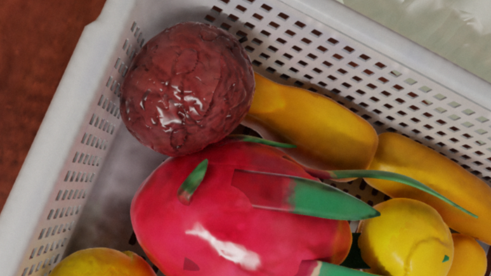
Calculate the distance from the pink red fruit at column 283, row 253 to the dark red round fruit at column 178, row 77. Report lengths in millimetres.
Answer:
It's about 108 mm.
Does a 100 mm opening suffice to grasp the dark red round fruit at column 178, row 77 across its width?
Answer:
Yes
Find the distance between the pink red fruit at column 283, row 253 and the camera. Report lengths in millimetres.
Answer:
378 mm, roughly.
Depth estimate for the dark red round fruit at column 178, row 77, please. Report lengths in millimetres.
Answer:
Looks like 365 mm.
